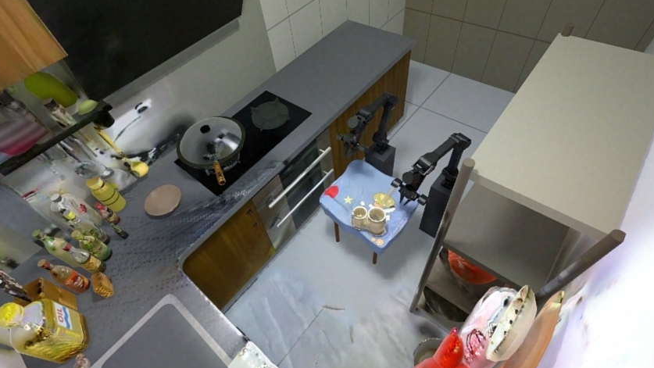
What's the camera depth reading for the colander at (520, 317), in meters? 0.76
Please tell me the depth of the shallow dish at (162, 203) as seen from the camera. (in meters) 1.67
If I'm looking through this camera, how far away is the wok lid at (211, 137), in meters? 1.63
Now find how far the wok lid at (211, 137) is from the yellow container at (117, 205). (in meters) 0.58
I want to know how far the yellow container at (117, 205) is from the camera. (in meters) 1.64
